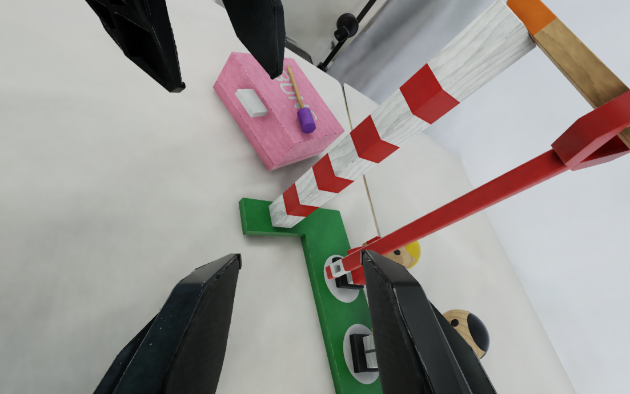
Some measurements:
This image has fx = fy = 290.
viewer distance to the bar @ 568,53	113 mm
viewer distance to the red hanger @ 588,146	98 mm
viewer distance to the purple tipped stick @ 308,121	262 mm
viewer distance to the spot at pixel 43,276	144 mm
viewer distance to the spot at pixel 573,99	584 mm
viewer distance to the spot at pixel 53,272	148 mm
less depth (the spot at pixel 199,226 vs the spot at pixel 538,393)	The spot at pixel 199,226
